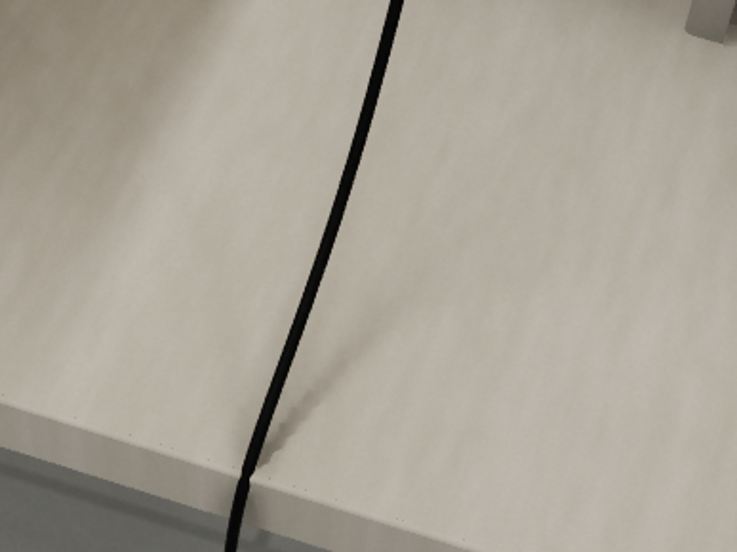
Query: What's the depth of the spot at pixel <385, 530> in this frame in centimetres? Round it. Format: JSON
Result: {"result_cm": 69}
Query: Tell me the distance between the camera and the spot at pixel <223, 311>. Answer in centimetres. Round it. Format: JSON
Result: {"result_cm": 73}
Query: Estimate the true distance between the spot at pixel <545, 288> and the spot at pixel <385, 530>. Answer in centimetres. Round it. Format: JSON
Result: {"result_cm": 11}
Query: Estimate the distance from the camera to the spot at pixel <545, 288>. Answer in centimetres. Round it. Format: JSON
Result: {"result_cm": 75}
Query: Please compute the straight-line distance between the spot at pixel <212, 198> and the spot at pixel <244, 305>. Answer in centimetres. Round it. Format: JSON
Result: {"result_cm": 5}
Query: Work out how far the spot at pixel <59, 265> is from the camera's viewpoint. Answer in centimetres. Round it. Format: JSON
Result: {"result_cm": 74}
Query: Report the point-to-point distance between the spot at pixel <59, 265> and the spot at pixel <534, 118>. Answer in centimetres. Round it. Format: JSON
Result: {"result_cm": 19}
